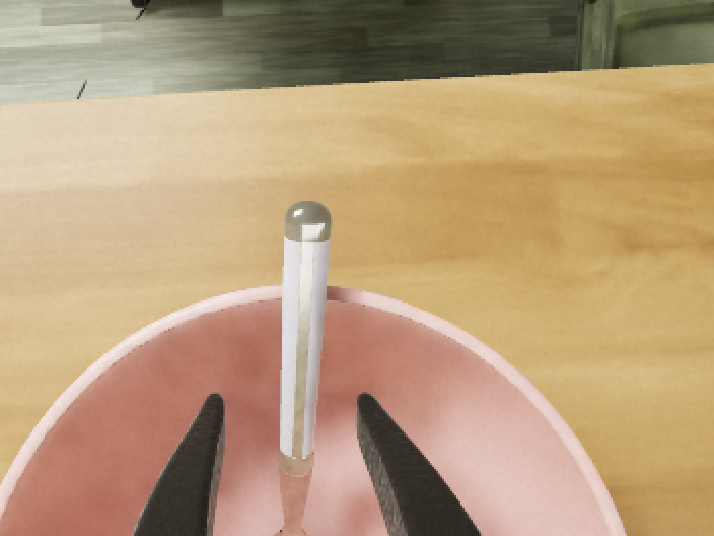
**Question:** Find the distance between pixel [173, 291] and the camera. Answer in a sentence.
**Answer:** As far as I can tell, pixel [173, 291] is 26.0 cm from the camera.

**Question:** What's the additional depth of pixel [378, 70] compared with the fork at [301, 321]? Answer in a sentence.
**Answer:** From the camera, pixel [378, 70] is more distant than the fork at [301, 321] by 108.0 cm.

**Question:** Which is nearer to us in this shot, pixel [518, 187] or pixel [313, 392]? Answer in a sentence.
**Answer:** Of pixel [518, 187] and pixel [313, 392], the camera is closer to pixel [313, 392].

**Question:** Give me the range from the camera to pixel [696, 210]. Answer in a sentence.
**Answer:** In this image, the depth of pixel [696, 210] is roughly 30.2 cm.

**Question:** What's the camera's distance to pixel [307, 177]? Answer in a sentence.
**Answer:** The depth at pixel [307, 177] is 27.6 cm.

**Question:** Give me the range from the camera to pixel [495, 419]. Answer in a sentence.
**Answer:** The camera sees pixel [495, 419] at a depth of 21.7 cm.

